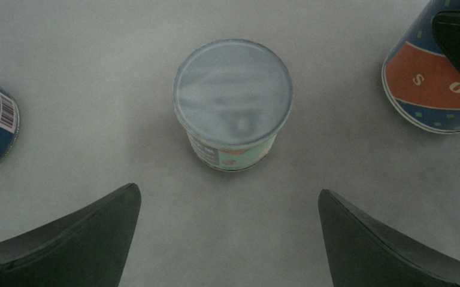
left or right for point 204,9
Tell me briefly.
Pretty sure it's left.
State the lateral offset of point 112,188 with respect to the gripper tips. Tell me briefly.
From here, 85 mm left.
Under 100 mm from my fingertips to point 453,33? Answer yes or no.
no
How far ahead, along the approach direction, is point 204,9 from the gripper fingers? Tell me briefly.
That'd be 186 mm.
After going 90 mm forward, am I still short of point 112,188? Answer yes or no.
no
